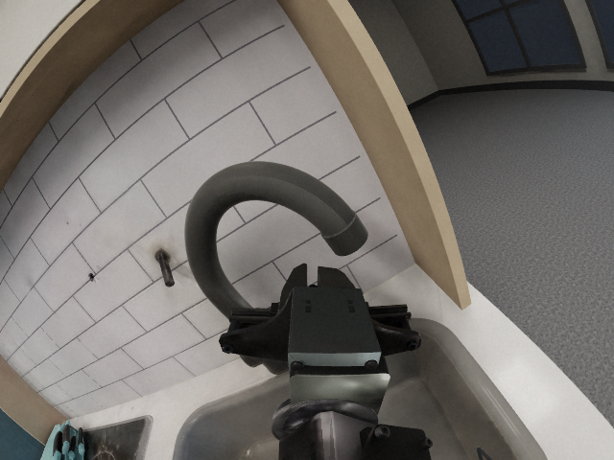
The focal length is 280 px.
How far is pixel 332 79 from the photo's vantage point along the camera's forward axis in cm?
16.6

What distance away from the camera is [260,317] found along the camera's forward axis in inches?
5.54

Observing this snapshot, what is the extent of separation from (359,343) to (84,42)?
220 millimetres

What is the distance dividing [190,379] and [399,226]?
0.869ft

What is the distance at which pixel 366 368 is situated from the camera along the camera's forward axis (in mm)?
75

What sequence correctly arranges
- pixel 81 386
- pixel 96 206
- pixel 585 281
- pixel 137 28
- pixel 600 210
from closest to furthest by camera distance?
1. pixel 137 28
2. pixel 96 206
3. pixel 81 386
4. pixel 585 281
5. pixel 600 210

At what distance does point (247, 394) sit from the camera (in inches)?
7.82

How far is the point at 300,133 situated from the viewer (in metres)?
0.189

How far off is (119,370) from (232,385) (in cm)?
15.3

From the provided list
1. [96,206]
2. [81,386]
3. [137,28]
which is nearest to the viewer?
[137,28]

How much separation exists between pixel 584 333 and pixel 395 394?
0.784 metres

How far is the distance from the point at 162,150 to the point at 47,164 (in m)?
0.119

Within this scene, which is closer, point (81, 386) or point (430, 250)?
point (430, 250)

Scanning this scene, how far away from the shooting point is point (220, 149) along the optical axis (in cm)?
18.5

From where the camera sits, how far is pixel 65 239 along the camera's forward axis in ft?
0.614

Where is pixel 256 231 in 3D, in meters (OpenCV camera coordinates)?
(-0.038, 0.001, 0.210)

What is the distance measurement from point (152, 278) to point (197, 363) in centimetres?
10.6

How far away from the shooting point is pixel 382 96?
0.383 ft

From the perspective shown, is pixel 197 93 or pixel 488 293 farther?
pixel 488 293

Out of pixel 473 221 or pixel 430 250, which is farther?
pixel 473 221

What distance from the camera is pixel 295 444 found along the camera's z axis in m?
0.074

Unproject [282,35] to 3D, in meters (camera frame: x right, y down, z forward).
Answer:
(-0.017, -0.135, 0.162)

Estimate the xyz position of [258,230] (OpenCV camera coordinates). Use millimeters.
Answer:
(-37, 0, 210)
